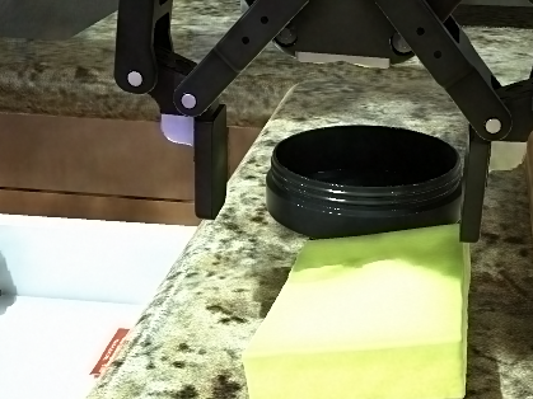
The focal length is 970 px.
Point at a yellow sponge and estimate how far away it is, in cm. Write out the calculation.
Pixel: (415, 332)
Endpoints: (263, 320), (466, 312)
Apparent size = sqrt((466 - 263)**2 + (320 - 312)**2) = 203 px
Physical size ~ 6.8 cm
Distance = focal length * physical size / apparent size = 970 * 6.8 / 203 = 32.5 cm
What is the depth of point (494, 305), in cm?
38.7
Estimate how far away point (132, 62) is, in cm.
31.8
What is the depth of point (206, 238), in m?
0.441
